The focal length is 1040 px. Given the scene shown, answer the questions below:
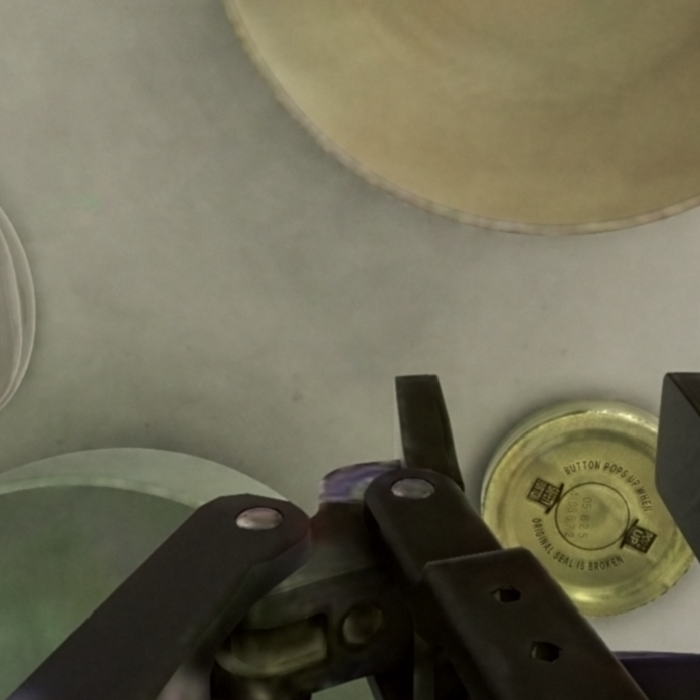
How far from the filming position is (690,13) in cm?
26.3

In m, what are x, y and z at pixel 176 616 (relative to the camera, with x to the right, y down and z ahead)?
(-0.017, 0.025, 0.103)

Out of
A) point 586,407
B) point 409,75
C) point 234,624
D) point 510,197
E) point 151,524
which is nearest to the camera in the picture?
point 234,624

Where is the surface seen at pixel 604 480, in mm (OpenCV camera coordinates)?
(74, 38, 301)

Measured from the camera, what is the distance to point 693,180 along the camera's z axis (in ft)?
0.733

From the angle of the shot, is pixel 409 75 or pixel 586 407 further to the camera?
pixel 586 407

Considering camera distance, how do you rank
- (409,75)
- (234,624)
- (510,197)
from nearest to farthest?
(234,624), (510,197), (409,75)

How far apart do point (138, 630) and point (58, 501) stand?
0.749 ft

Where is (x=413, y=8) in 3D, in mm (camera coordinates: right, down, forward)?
(17, -91, 274)

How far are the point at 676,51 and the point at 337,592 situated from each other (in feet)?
0.648

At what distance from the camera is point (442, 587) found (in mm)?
100

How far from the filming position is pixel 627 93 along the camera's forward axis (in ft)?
0.873

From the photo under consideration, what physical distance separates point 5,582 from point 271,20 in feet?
0.632

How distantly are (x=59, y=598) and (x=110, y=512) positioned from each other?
3.5 cm

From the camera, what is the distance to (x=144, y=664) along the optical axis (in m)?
0.096

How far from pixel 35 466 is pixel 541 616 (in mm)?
191

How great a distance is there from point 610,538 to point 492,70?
139mm

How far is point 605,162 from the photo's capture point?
9.82 inches

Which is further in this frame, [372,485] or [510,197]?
[510,197]

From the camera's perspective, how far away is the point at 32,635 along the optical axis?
33.7cm

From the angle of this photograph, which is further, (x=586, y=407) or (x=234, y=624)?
(x=586, y=407)

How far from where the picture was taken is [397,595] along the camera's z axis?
0.405 feet

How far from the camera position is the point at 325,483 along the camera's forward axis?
0.139 meters
